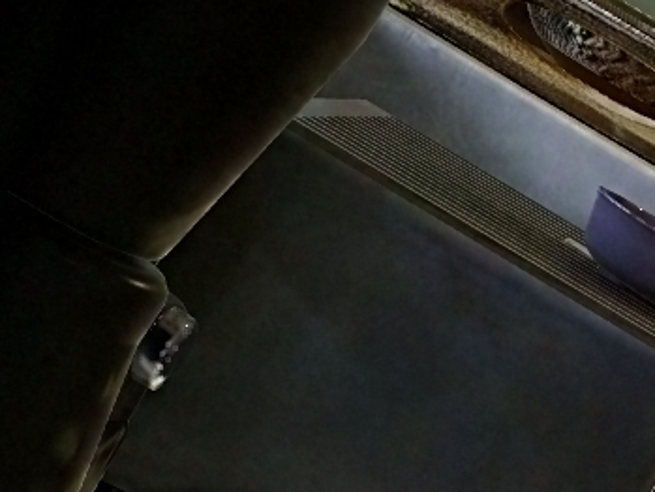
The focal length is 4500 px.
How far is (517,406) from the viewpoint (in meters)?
2.44

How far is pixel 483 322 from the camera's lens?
244.5 cm

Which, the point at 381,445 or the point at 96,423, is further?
the point at 381,445

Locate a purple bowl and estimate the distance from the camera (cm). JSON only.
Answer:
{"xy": [622, 252], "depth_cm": 256.3}

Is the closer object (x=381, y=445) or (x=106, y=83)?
(x=106, y=83)

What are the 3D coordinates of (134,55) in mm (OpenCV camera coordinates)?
(-79, -78, 1850)

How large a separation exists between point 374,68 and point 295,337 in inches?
21.12

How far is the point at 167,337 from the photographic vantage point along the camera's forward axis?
217.5 cm

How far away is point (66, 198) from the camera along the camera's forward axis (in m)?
1.87

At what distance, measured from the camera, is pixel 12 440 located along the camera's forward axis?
1882mm

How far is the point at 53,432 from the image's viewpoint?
6.210ft

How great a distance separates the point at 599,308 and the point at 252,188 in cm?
20.1

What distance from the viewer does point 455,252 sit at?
2.45 meters

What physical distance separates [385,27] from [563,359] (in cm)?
57.4

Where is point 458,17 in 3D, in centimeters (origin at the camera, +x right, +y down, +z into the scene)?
(8.7, -15.1, 298.8)

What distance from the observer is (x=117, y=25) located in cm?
184.8

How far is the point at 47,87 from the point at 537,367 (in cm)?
63.6
